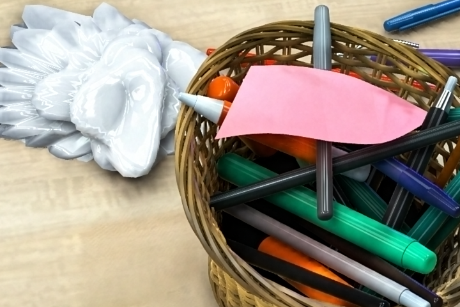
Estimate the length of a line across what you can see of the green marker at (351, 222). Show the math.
True span ≈ 1.5 cm
Edges: (344, 239), (357, 212)
Span in the image = √((357 - 344)² + (239 - 212)²) = 30 px
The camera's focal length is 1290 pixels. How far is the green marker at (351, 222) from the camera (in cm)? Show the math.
Depth = focal length · true span / span in the image = 1290 · 1.5 / 30 = 64.5 cm
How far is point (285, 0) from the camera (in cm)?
86.1
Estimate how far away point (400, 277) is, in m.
0.615
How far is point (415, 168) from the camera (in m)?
0.656
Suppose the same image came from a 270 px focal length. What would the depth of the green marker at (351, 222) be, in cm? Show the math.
Depth = focal length · true span / span in the image = 270 · 1.5 / 30 = 13.5 cm
